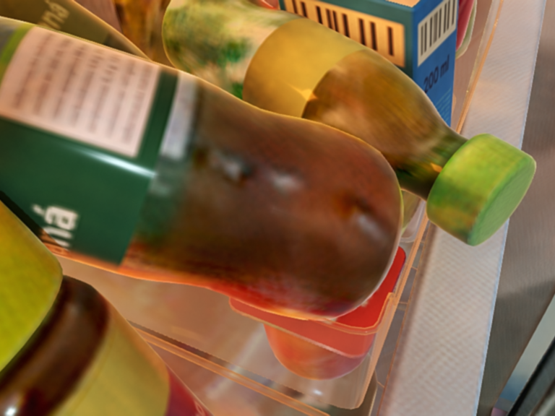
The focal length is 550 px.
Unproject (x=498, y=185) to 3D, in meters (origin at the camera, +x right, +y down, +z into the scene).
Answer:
(0.060, -0.006, 0.152)

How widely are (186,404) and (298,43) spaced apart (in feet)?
0.409

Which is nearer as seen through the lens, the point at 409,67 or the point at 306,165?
the point at 306,165

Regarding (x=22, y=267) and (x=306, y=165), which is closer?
(x=22, y=267)

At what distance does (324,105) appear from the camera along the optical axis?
17.8 cm

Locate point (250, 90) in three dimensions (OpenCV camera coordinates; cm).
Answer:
(-1.0, -4.2, 19.8)

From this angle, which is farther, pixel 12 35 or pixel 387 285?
pixel 387 285

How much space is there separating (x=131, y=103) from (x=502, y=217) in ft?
0.382

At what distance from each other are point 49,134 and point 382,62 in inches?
4.54

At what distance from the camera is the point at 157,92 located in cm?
11.6

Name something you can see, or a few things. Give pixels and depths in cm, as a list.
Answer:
- soda bottle (286, 200): 12.2 cm

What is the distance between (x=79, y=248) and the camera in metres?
0.118

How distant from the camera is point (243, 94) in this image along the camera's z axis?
20.1cm

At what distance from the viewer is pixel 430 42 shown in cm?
20.9

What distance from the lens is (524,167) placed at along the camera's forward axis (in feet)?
0.515

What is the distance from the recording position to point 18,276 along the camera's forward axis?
0.297 ft

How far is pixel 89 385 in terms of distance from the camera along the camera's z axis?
0.095 metres

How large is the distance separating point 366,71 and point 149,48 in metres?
0.111
